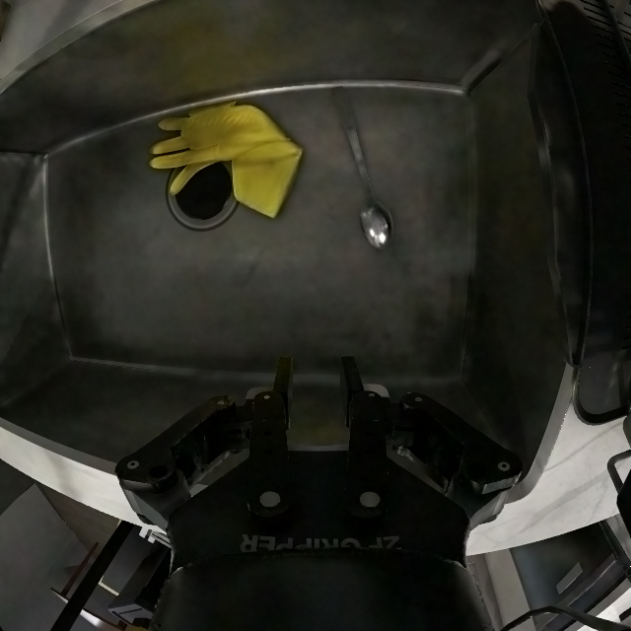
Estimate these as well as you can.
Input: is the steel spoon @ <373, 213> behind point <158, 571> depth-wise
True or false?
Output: false
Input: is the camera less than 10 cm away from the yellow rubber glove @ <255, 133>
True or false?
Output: false
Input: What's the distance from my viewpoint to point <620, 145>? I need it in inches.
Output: 4.4 in
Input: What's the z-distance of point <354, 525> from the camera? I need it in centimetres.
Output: 6.9 cm
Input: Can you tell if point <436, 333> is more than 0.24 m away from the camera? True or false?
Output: true
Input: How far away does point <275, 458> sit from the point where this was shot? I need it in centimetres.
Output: 8.8 cm
